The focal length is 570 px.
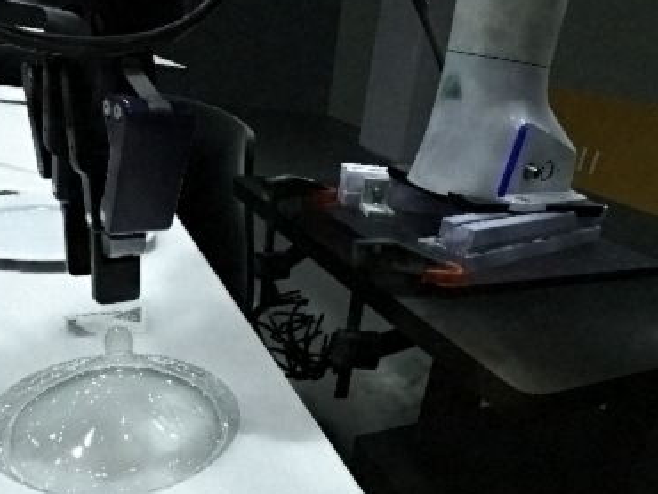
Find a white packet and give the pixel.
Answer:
(128, 318)

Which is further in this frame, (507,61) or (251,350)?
(507,61)

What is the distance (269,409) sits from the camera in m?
0.334

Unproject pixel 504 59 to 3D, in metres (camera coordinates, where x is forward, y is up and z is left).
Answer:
(0.601, 0.182, -0.177)

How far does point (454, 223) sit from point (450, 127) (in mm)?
129

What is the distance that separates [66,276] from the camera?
0.473 metres

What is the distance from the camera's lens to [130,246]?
0.875 feet

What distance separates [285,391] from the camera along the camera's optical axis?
354mm

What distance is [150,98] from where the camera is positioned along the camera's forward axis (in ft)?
0.751

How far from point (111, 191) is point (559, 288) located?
0.484 m

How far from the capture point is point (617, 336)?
49.1cm

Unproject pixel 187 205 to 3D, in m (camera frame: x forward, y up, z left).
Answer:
(1.191, 0.075, 0.281)

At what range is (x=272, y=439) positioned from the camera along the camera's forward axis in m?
0.307

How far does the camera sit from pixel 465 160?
626 millimetres

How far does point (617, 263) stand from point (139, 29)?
593 mm

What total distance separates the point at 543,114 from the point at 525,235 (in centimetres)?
13.3
